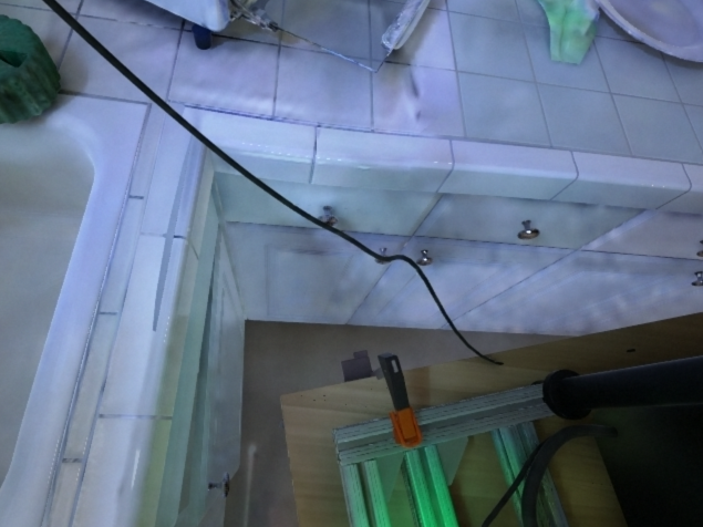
Operator: Where along the depth axis is the green cloth near x=569, y=2, counting from the camera?
Robot: 0.583 meters
Operator: Where along the depth axis is the white plate near x=685, y=21, counting from the camera?
Robot: 0.645 meters
Operator: Where along the depth axis is the cabinet door near x=539, y=299, counting from the camera?
Robot: 0.946 meters
Operator: Where along the depth axis is the spot at x=135, y=68, counting from the camera?
Robot: 0.407 meters
Operator: Where along the depth axis is the spot at x=693, y=488, counting from the camera?
Robot: 0.389 meters
Operator: Where along the depth axis is the spot at x=608, y=312, counting from the camera?
Robot: 1.057 meters
